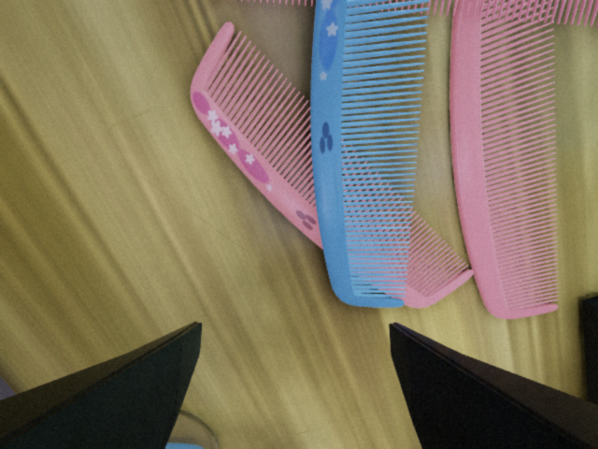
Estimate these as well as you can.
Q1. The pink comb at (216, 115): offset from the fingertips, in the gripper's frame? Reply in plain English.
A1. The hand-frame displacement from the fingertips to the pink comb at (216, 115) is 42mm to the left, 111mm up and 20mm forward.

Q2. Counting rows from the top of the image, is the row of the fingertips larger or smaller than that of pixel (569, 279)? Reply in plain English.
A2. The row number is larger for the fingertips.

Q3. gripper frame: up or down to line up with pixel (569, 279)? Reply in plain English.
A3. To aim directly at pixel (569, 279), the end effector must shift, in its own frame, up.

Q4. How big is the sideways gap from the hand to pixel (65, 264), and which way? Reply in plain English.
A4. The left-right offset of pixel (65, 264) with respect to the end effector is 149mm to the left.

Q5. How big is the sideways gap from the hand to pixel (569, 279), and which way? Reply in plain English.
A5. The left-right offset of pixel (569, 279) with respect to the end effector is 178mm to the right.

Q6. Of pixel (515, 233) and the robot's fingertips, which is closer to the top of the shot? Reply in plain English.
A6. Pixel (515, 233) is nearer the top of the shot than the robot's fingertips.

